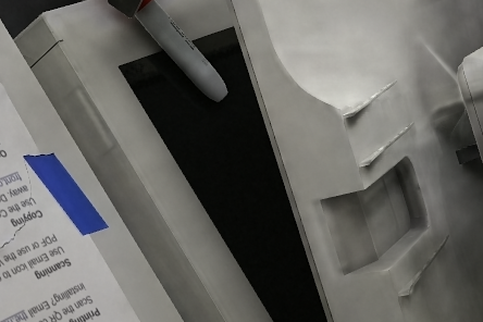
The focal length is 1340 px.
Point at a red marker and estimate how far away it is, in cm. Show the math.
Pixel: (156, 23)
Edge pixels: (143, 6), (222, 98)
Size in the image = sqrt((222 - 143)^2 + (98 - 6)^2) = 121 px
Real size: about 8.6 cm
Distance from the camera = focal length * real size / size in the image = 1340 * 8.6 / 121 = 95.2 cm
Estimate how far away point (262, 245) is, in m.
0.921
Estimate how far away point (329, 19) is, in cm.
85.6
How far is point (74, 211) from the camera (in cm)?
85.3
